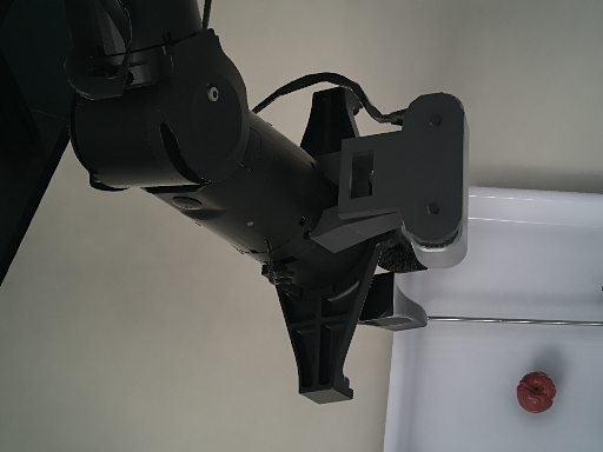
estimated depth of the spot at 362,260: 889 millimetres
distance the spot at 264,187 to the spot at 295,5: 310 millimetres
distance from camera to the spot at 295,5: 1108 millimetres
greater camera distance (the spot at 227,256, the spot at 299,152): the spot at 227,256
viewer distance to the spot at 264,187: 821 millimetres
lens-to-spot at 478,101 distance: 1070 millimetres
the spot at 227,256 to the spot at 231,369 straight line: 69 millimetres
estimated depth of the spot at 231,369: 1012 millimetres
